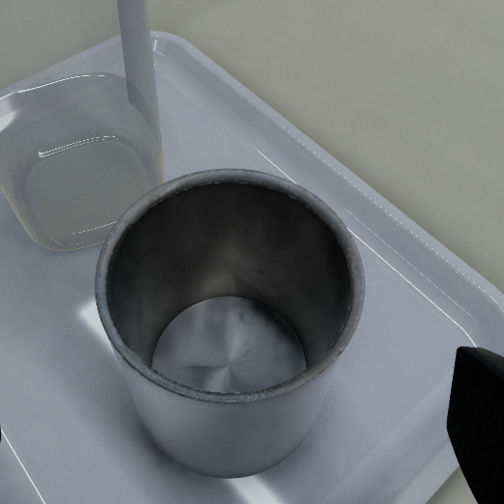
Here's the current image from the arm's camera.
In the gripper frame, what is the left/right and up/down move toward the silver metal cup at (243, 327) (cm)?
To line the gripper up with the silver metal cup at (243, 327) in its own frame, it should move 0.7 centimeters right and 2.8 centimeters down.
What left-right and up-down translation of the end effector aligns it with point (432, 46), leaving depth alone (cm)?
Shift 12.3 centimeters right and 7.2 centimeters up.
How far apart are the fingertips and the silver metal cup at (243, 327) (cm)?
Roughly 8.7 centimeters.
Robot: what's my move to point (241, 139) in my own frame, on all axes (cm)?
Shift 0.9 centimeters right, 2.7 centimeters up and 17.7 centimeters forward.
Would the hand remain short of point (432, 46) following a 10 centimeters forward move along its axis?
Yes
